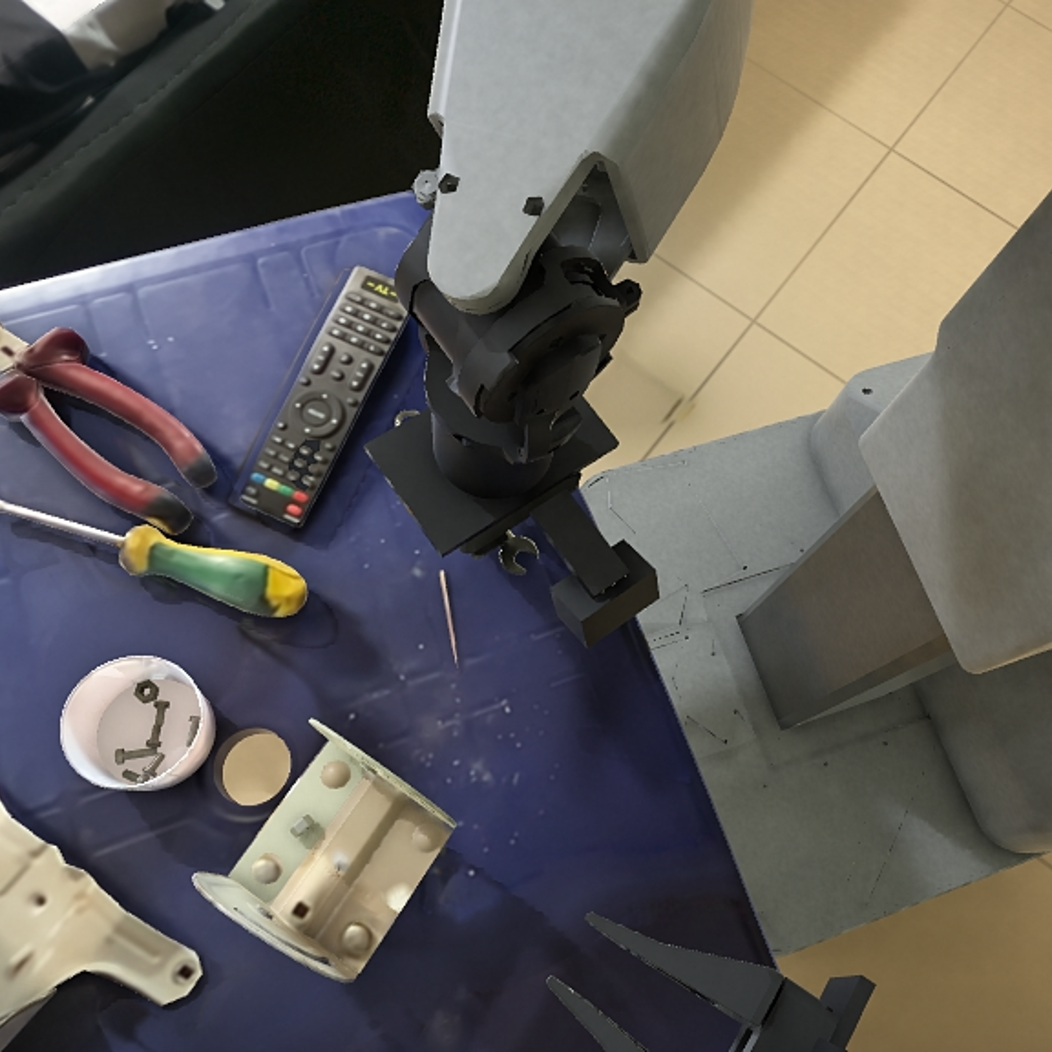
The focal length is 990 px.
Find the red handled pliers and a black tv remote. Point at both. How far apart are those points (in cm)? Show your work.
Red handled pliers: at (30, 368), depth ≈ 56.4 cm
Black tv remote: at (296, 477), depth ≈ 55.7 cm
Gap in the image plane ≈ 16.7 cm
Depth gap = 56.4 - 55.7 = 0.7 cm
Distance = √(gap in the image plane² + depth gap²) = √(16.7² + 0.7²) = 16.7 cm
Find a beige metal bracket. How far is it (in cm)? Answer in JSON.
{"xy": [31, 923], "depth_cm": 46.8}
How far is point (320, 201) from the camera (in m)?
1.18
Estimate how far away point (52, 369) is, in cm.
56.5
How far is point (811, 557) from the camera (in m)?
0.79
